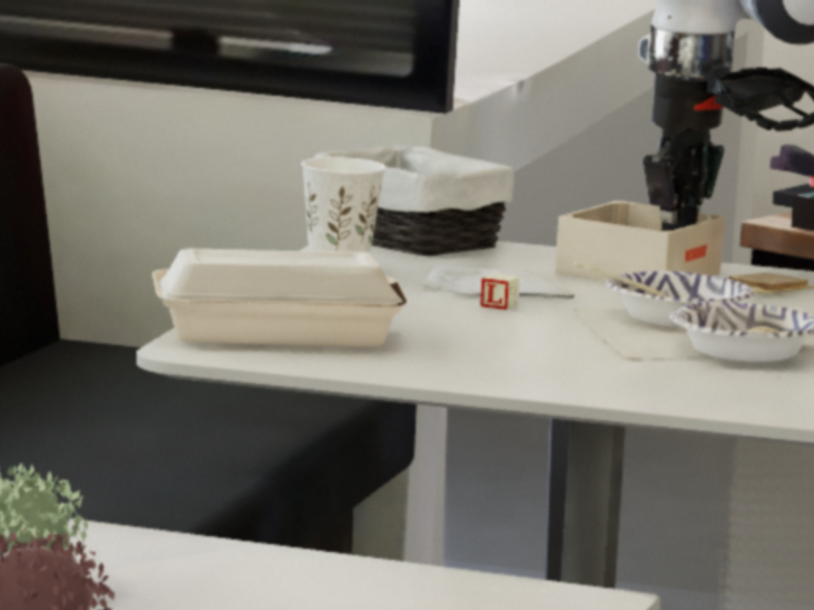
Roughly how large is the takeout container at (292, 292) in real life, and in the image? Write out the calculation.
True size ≈ 23.9 cm
Edges: (158, 296), (407, 299)
Size in pixels = √((407 - 158)² + (299 - 296)²) = 249 px
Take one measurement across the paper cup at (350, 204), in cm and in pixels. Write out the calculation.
True size ≈ 7.5 cm
Edges: (306, 203), (377, 205)
Size in pixels = √((377 - 306)² + (205 - 203)²) = 71 px
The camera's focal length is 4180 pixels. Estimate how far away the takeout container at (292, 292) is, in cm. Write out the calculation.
Distance = focal length · true size / size in pixels = 4180 · 23.9 / 249 = 401.2 cm
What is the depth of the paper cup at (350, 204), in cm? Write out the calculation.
Distance = focal length · true size / size in pixels = 4180 · 7.5 / 71 = 441.5 cm
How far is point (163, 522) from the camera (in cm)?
436.2
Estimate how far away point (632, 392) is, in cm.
388.3
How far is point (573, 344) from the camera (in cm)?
408.3
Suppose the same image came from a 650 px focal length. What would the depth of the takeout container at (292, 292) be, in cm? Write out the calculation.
Distance = focal length · true size / size in pixels = 650 · 23.9 / 249 = 62.4 cm
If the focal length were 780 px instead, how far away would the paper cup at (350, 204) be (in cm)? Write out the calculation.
Distance = focal length · true size / size in pixels = 780 · 7.5 / 71 = 82.4 cm
